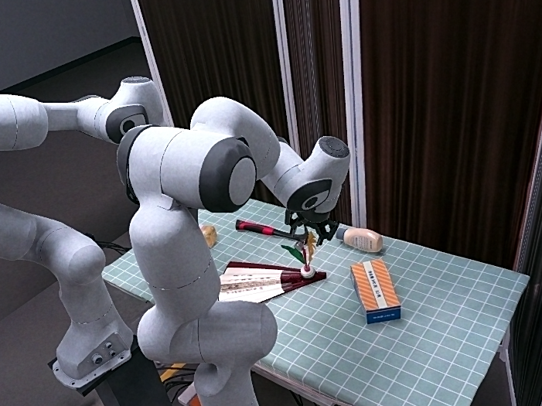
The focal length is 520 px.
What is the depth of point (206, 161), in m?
0.684
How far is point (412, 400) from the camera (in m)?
1.159
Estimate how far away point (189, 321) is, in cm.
82.4
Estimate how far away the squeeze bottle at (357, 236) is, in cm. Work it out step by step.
Real size ≈ 12.4 cm
Endpoints: (344, 232), (382, 245)
Size in the image = √((382 - 344)² + (245 - 232)²) = 40 px
Depth = focal length · real size / size in the image = 520 · 12.4 / 40 = 161.2 cm
